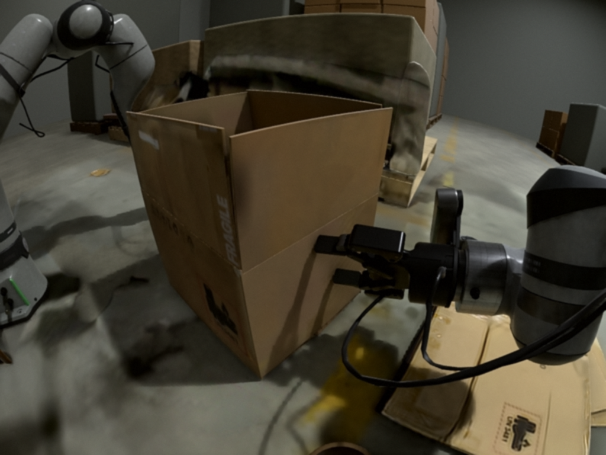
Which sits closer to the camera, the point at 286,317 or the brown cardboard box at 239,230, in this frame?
brown cardboard box at 239,230
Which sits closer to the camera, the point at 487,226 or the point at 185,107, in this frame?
point at 185,107
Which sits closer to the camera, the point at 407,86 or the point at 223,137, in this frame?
point at 223,137
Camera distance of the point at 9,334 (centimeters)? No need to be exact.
33
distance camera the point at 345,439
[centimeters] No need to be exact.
30
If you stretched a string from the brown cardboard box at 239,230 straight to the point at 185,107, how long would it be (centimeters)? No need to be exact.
31
